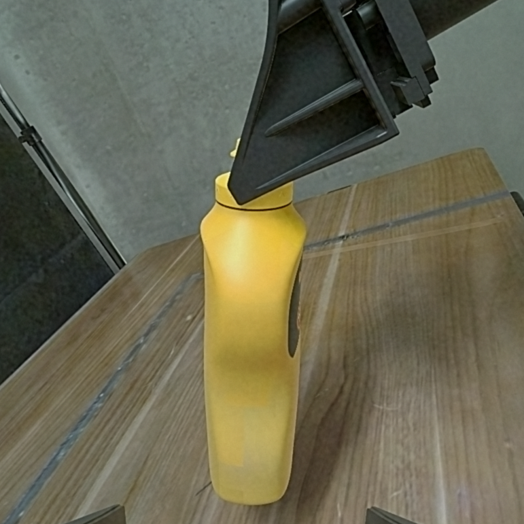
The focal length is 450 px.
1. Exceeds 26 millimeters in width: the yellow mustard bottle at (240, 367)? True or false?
True
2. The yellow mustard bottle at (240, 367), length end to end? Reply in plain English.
It measures roughly 160 millimeters.
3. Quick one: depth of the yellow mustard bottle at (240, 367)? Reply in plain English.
About 223 millimeters.
